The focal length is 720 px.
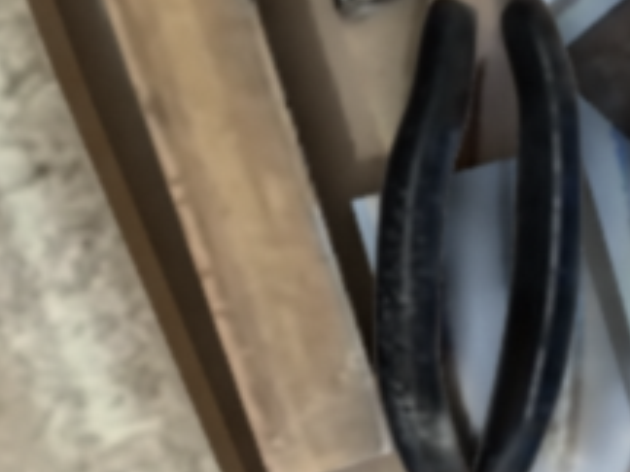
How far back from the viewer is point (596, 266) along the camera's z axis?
235 mm

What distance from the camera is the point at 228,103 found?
0.731 ft

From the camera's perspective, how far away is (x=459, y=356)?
0.228m

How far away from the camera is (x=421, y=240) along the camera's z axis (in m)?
0.213

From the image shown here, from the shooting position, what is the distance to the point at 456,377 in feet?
0.745

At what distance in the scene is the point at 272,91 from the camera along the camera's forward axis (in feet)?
0.733

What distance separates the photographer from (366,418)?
21.4 centimetres

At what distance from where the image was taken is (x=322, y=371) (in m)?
0.216
